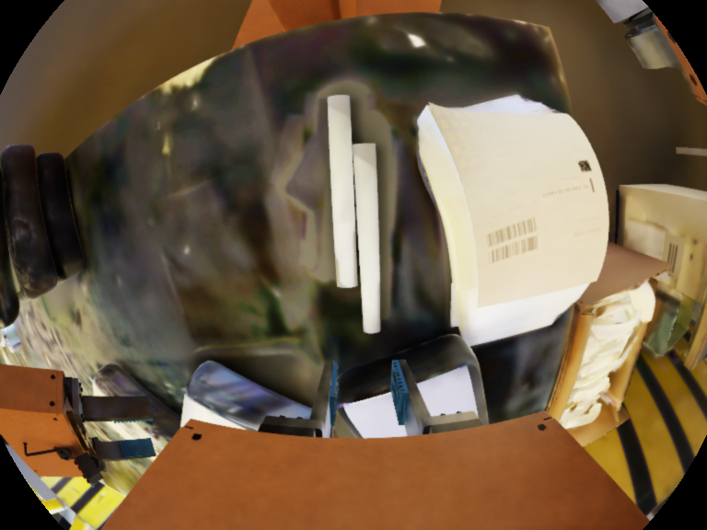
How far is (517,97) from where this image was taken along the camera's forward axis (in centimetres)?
16.6

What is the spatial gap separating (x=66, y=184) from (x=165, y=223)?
190 millimetres

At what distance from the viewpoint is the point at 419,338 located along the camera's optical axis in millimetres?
240

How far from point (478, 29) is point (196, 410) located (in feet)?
1.448

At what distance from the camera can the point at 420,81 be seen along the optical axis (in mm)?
173

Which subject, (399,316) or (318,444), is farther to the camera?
(399,316)

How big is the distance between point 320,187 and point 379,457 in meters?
0.181

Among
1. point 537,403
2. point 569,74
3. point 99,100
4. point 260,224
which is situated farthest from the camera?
point 99,100

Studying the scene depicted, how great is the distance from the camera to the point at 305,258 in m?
0.219

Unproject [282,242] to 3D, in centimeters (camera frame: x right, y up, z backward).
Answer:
(-5.8, 1.8, -21.5)

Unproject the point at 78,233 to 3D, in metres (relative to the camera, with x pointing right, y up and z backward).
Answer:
(-0.350, 0.041, -0.215)

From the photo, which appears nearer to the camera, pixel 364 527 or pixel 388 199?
pixel 364 527

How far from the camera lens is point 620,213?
0.819 m

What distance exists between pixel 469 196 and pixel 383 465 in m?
0.144

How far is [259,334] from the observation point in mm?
243

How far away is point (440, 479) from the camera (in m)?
0.064

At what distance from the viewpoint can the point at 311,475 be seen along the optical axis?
6.8 cm

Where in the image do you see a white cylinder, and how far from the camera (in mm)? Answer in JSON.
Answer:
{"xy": [372, 306], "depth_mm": 219}
